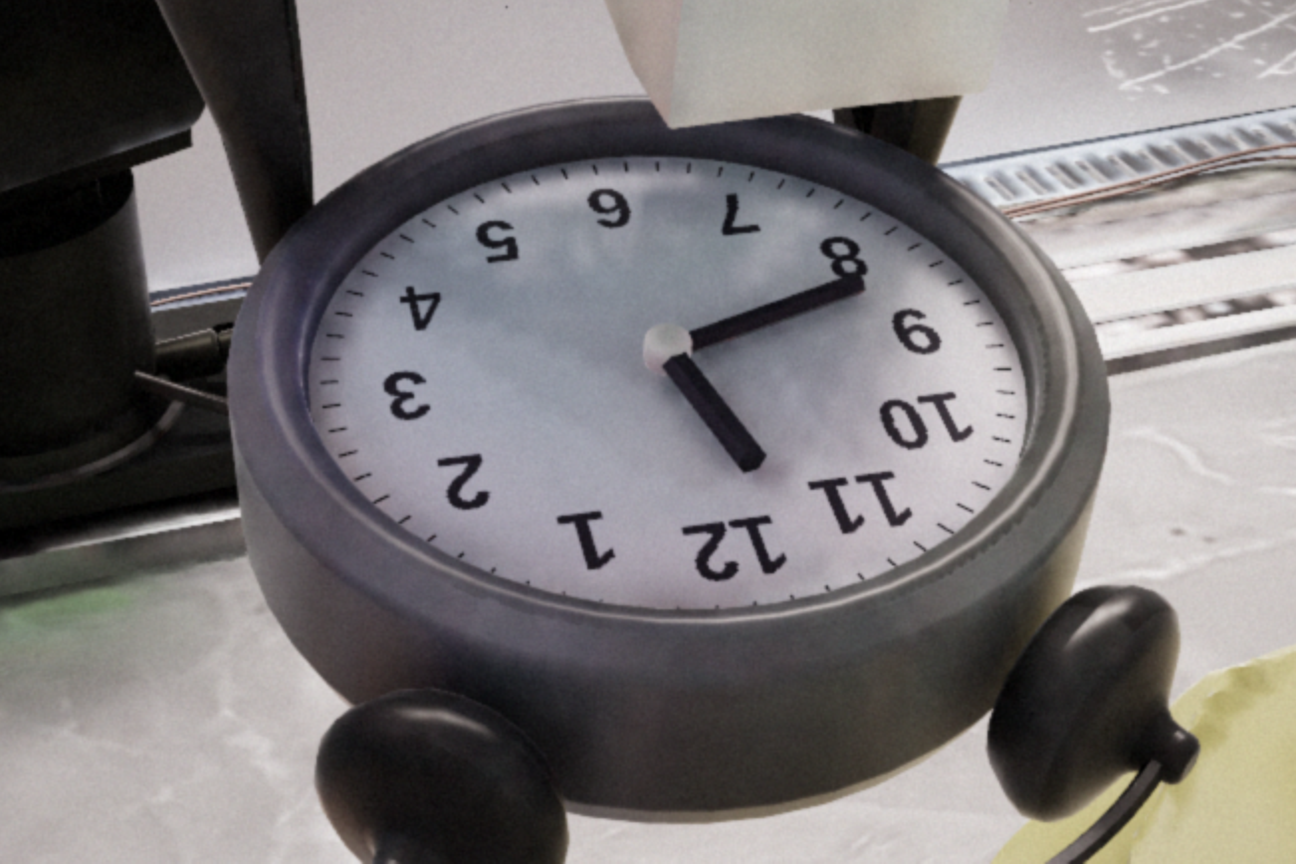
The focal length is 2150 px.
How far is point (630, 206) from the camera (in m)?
0.280
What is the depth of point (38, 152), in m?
0.440
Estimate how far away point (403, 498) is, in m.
0.237
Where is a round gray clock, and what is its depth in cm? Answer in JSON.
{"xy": [795, 345], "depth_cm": 25.9}
